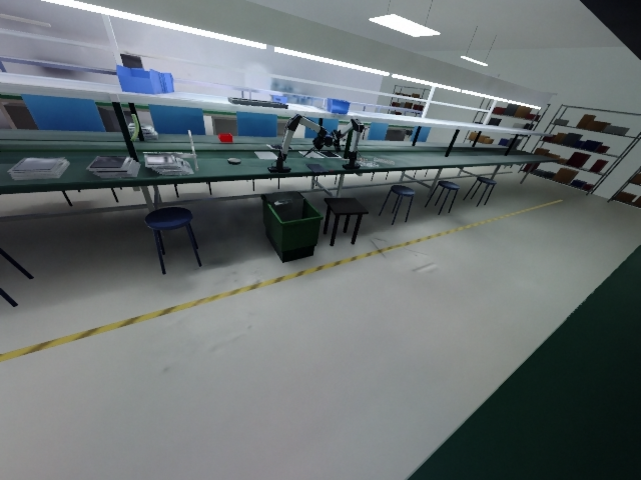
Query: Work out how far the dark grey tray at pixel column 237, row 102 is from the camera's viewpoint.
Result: The dark grey tray at pixel column 237, row 102 sits about 1.85 metres away.
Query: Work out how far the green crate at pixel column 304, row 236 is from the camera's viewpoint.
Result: The green crate at pixel column 304, row 236 sits about 2.01 metres away.
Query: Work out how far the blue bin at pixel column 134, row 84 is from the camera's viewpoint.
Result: The blue bin at pixel column 134, row 84 sits about 1.59 metres away.
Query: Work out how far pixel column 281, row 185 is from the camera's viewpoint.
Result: Pixel column 281, row 185 sits about 3.56 metres away.
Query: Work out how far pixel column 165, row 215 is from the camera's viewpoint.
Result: Pixel column 165, row 215 sits about 1.69 metres away.
